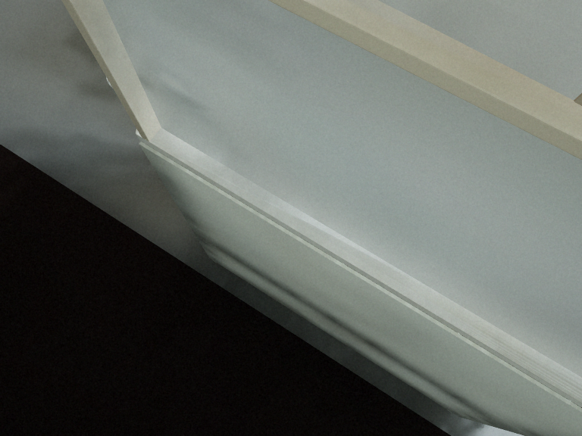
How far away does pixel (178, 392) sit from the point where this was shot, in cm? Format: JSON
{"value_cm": 84.9}
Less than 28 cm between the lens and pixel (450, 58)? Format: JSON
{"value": true}
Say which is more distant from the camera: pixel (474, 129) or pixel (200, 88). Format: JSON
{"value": "pixel (200, 88)"}
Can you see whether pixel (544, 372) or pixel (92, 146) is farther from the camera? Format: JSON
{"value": "pixel (92, 146)"}
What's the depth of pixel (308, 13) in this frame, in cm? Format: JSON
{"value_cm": 15.7}
